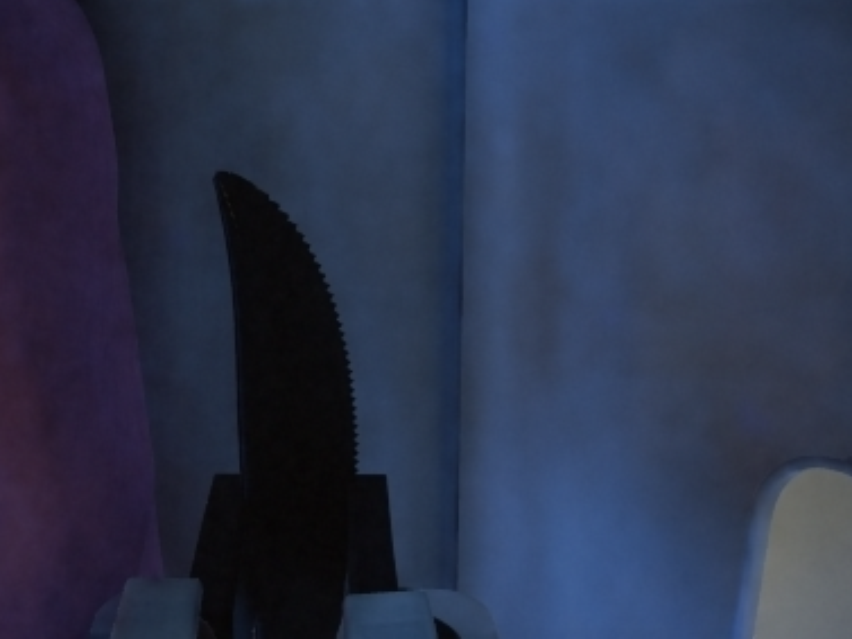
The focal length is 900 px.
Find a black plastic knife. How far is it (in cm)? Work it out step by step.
Location: (292, 558)
Opposite edges: (237, 407), (352, 397)
Apparent span = √((352 - 237)² + (407 - 397)²) = 115 px
Real span ≈ 1.8 cm
Depth = focal length × real span / apparent span = 900 × 1.8 / 115 = 14.1 cm
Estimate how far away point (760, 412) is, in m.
0.12
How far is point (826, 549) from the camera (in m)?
0.28
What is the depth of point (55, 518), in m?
0.14
